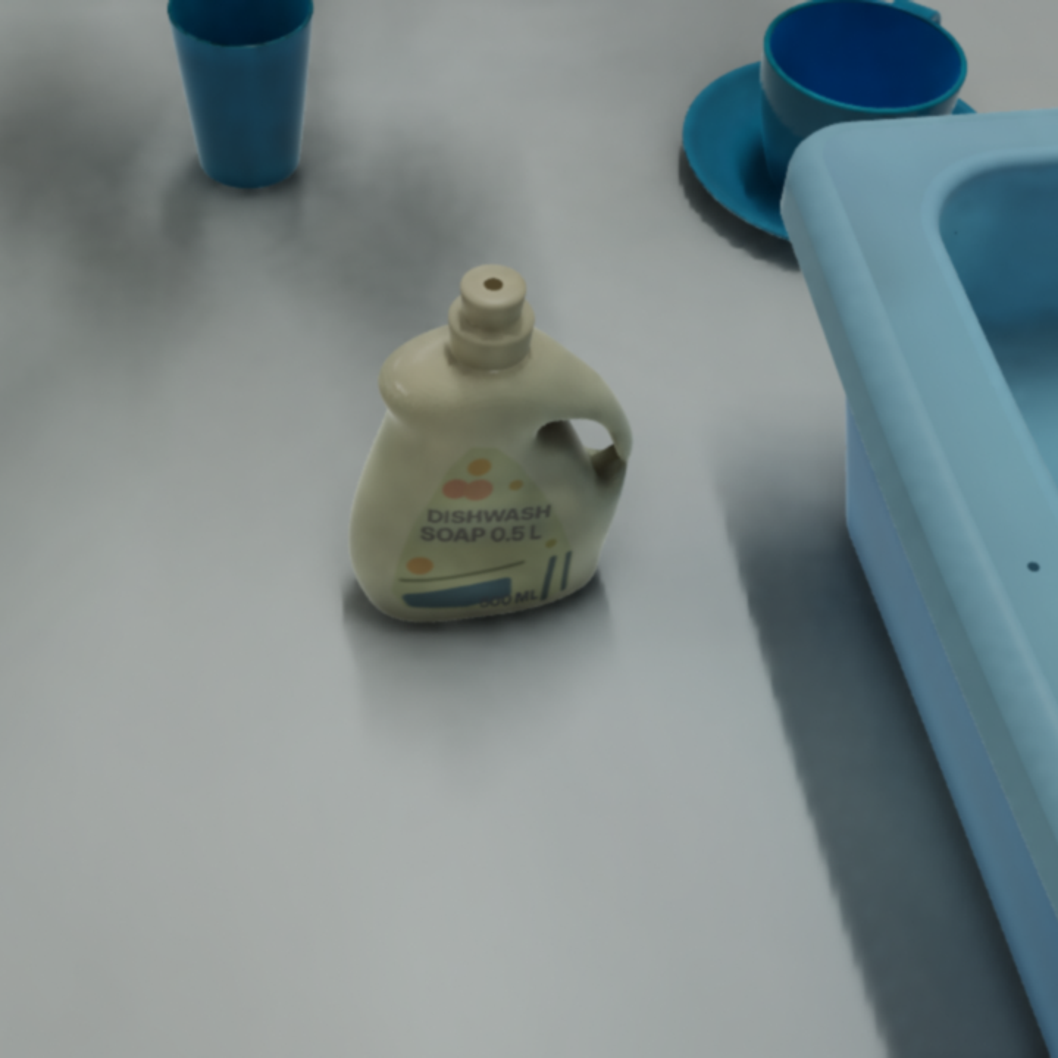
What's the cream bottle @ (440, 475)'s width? About 6.0 centimeters.
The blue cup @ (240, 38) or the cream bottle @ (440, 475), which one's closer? I'd say the cream bottle.
